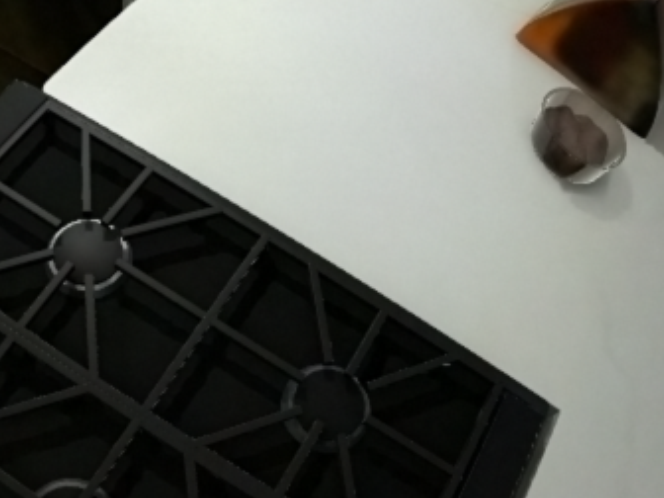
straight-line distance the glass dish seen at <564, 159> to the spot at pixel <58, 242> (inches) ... 24.6
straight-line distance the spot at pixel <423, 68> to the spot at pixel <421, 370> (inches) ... 17.9
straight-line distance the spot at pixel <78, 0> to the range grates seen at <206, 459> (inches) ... 48.4
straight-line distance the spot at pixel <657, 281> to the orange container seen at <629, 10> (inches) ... 14.6
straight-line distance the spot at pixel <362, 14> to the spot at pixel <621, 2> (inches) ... 14.3
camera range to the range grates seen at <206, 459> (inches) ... 25.3
